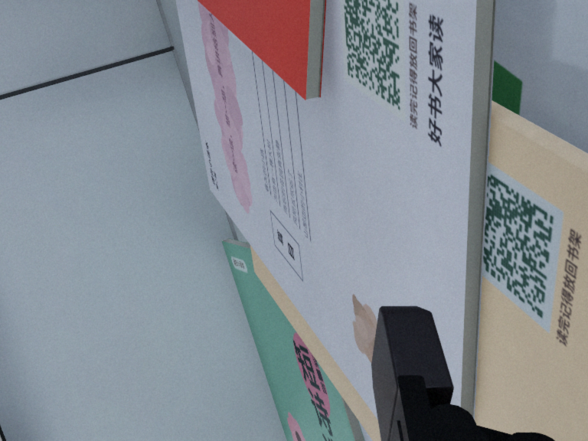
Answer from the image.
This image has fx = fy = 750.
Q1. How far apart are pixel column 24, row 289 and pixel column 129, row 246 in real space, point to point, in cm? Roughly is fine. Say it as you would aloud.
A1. seven centimetres

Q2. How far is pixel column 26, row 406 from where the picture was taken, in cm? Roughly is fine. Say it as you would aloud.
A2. forty-four centimetres

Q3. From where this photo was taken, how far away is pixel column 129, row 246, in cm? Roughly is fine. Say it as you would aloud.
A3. forty-five centimetres

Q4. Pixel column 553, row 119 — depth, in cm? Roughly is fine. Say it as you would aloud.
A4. sixteen centimetres

